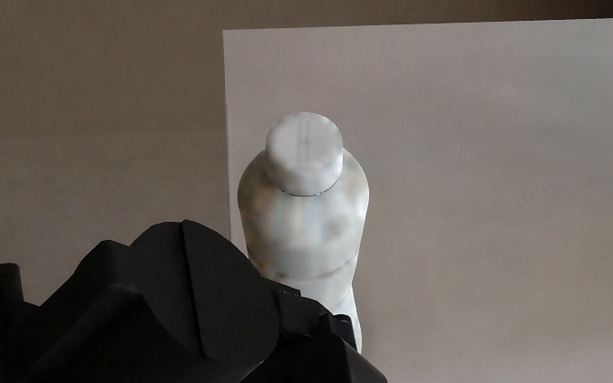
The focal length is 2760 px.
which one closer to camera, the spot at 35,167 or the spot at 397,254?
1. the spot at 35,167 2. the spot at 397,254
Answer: 2
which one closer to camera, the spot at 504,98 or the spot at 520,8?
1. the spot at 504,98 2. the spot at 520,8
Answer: 1
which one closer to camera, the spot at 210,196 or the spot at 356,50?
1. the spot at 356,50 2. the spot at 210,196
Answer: 1
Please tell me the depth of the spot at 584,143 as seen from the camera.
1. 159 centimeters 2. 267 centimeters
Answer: 1
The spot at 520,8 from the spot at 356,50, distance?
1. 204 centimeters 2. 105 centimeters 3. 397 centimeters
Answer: 2
